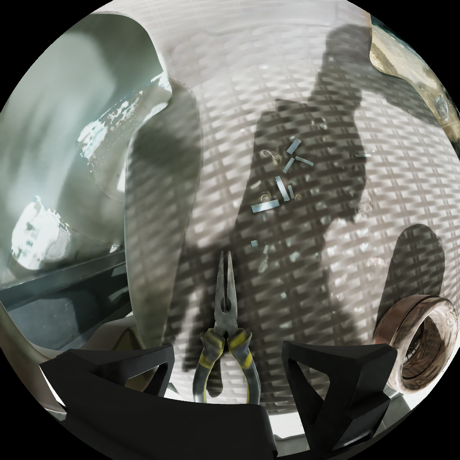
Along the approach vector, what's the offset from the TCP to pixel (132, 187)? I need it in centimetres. 5.7
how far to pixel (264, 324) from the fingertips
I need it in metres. 0.066
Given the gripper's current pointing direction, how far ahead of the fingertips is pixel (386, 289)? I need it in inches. 1.4
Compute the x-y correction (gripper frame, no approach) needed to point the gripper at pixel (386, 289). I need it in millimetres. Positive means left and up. (-176, 21)
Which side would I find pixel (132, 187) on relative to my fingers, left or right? left
